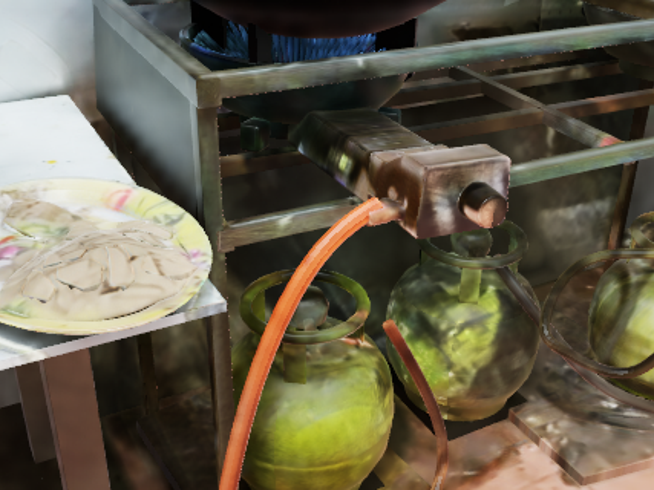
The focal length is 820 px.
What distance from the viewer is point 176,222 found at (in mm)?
761

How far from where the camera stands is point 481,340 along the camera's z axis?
4.164 ft

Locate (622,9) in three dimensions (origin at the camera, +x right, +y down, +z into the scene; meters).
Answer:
(0.398, -0.317, 1.100)

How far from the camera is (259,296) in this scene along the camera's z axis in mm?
1179

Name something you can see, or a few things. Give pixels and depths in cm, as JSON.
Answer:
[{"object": "meat slice", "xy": [118, 254], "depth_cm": 66.6}, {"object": "orange gas hose", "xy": [251, 398], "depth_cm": 74.3}, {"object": "burner knob", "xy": [481, 201], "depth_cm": 70.6}]

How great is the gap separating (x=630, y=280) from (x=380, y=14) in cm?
78.9

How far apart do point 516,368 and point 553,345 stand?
11.0 centimetres

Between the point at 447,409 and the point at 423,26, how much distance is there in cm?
64.5

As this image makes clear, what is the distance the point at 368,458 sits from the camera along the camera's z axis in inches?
44.98

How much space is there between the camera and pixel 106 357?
1.375m

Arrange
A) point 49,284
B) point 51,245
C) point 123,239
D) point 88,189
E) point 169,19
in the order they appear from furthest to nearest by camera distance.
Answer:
point 169,19, point 88,189, point 51,245, point 123,239, point 49,284

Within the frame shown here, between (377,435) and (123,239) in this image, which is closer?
(123,239)

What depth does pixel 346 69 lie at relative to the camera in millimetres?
788

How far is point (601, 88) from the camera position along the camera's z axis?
1655 mm

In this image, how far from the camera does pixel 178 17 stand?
1.188 meters

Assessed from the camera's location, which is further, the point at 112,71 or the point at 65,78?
the point at 65,78

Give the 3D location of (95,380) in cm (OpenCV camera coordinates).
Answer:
(-38.7, 22.7, 138.4)

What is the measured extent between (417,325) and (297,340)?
12.17 inches
